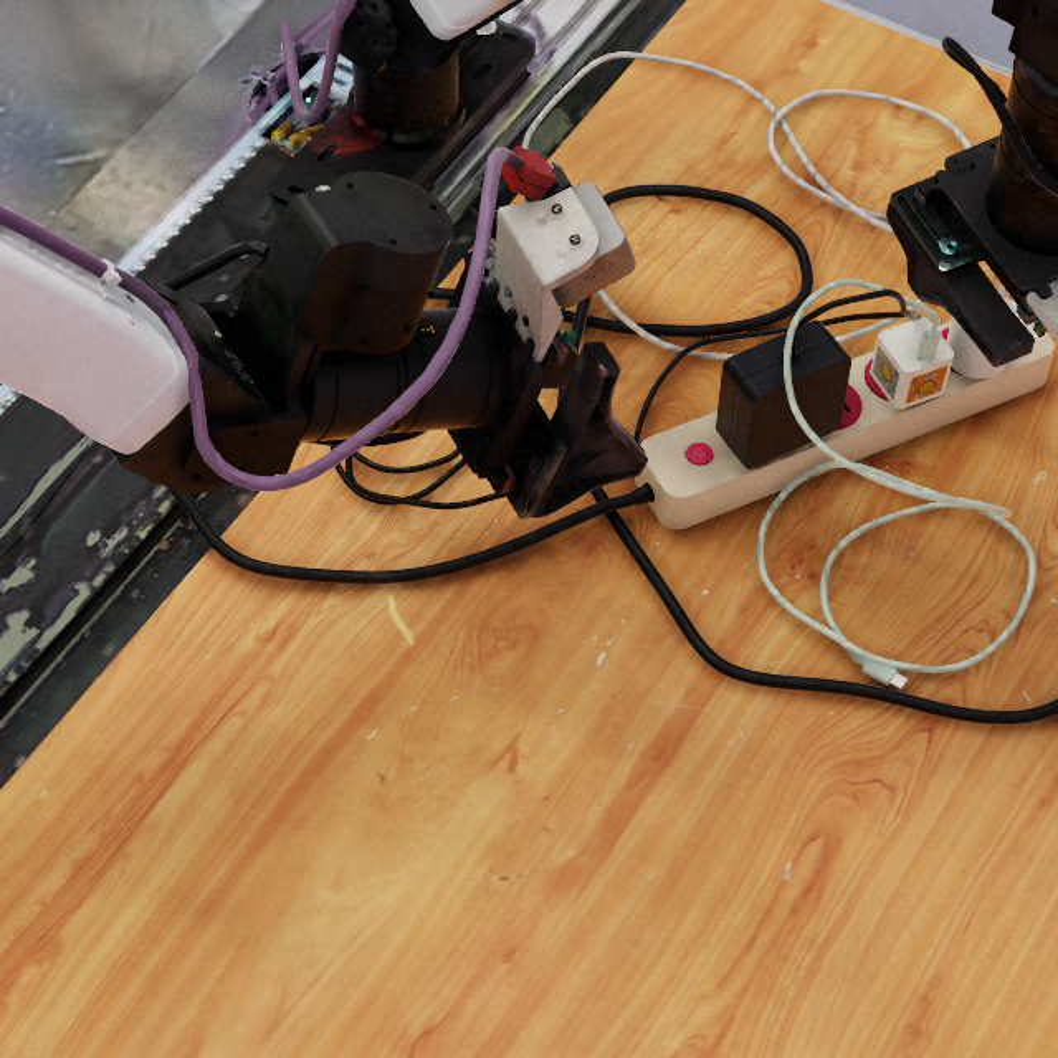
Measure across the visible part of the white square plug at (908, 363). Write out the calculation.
Physical size: about 4.7 cm
Edge pixels: (873, 377), (950, 348)
Apparent size = sqrt((950 - 873)^2 + (377 - 348)^2) = 82 px
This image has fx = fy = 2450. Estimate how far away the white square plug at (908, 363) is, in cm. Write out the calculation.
Depth = focal length * physical size / apparent size = 2450 * 4.7 / 82 = 140.4 cm
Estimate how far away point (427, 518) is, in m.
1.319
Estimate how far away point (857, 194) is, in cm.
147.4
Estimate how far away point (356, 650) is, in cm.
126.7
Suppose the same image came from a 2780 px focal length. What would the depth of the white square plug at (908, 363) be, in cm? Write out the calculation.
Depth = focal length * physical size / apparent size = 2780 * 4.7 / 82 = 159.3 cm
